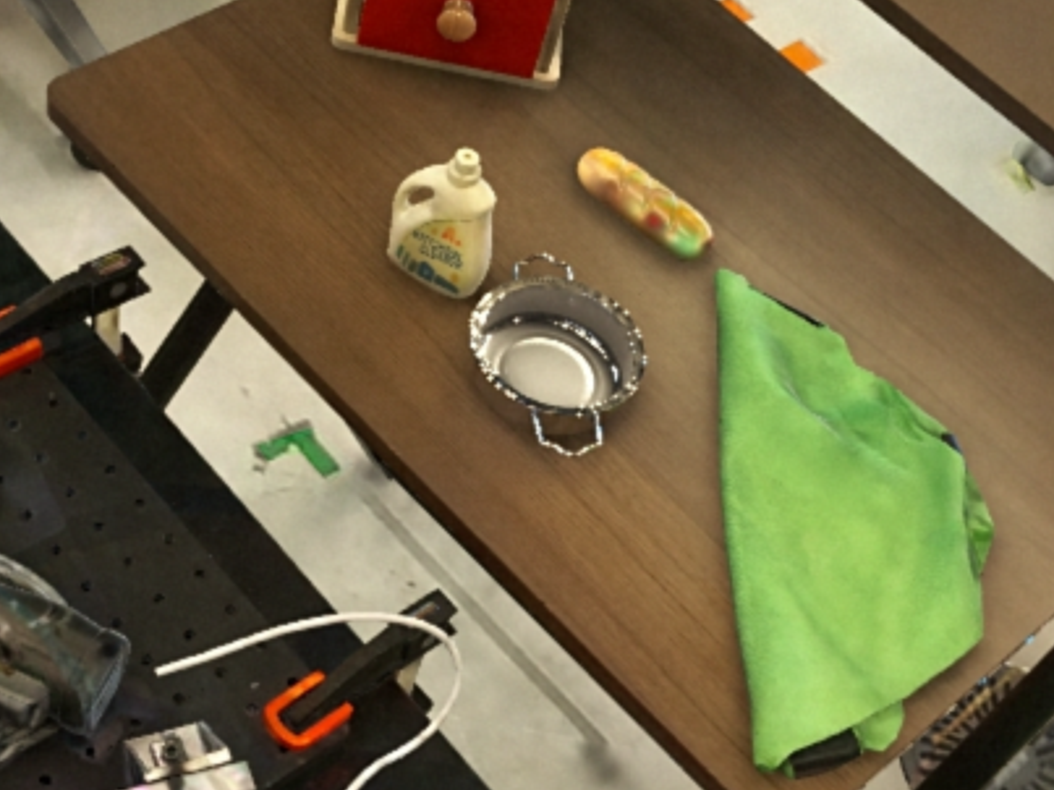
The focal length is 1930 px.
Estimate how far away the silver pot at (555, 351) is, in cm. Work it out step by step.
True span ~ 9.9 cm
Opposite edges: (481, 300), (619, 404)
Span in the image = sqrt((619 - 481)**2 + (404 - 300)**2) = 173 px
Distance from the camera = focal length * true span / span in the image = 1930 * 9.9 / 173 = 110.4 cm
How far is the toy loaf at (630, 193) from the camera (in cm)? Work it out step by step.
True span ~ 9.9 cm
Opposite edges: (582, 157), (708, 251)
Span in the image = sqrt((708 - 582)**2 + (251 - 157)**2) = 157 px
Distance from the camera = focal length * true span / span in the image = 1930 * 9.9 / 157 = 121.7 cm
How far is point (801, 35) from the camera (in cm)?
245.0
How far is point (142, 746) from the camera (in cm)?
89.8
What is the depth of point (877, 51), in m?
2.46
